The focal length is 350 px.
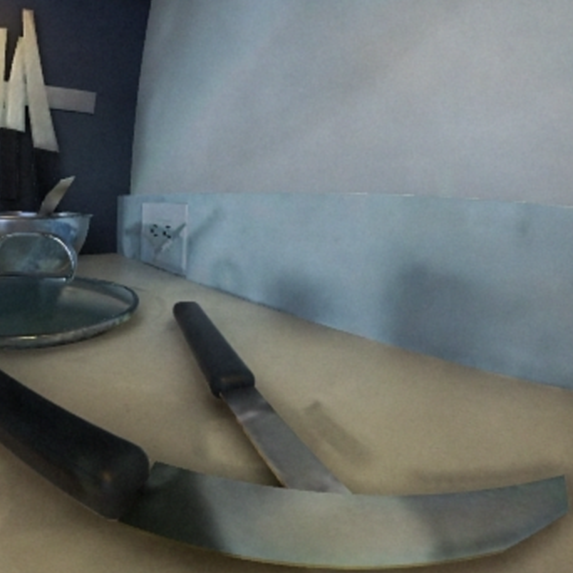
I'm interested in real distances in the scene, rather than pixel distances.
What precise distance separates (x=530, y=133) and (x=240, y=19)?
334 millimetres

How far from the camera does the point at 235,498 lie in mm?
81

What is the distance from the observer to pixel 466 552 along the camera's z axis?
0.064 meters

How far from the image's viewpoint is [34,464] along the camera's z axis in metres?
0.074

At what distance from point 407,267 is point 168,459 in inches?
6.96

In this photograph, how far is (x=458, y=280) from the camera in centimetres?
19.4

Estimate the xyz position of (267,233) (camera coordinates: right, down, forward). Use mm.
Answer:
(-17, -46, 296)

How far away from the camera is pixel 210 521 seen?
0.071 metres

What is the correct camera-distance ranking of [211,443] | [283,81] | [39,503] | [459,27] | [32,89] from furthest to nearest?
[32,89]
[283,81]
[459,27]
[211,443]
[39,503]

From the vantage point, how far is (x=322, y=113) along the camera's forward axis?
0.877ft

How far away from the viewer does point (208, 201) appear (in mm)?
348

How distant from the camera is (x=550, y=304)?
156mm

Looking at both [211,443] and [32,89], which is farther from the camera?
[32,89]

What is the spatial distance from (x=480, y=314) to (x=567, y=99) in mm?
146

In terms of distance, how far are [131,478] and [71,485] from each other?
18 mm

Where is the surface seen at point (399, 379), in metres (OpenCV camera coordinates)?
(0.062, 0.052, 0.179)
